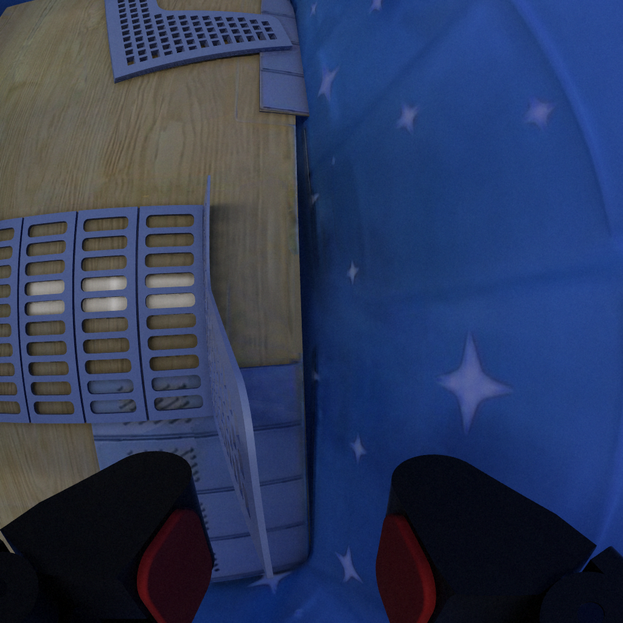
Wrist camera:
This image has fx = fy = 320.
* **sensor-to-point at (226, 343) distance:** 14.8 centimeters.
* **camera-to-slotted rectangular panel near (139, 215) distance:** 33.5 centimeters.
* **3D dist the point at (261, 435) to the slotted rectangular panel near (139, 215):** 30.7 centimeters.
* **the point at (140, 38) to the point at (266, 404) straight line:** 57.1 centimeters.
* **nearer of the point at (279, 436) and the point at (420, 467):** The point at (420, 467).
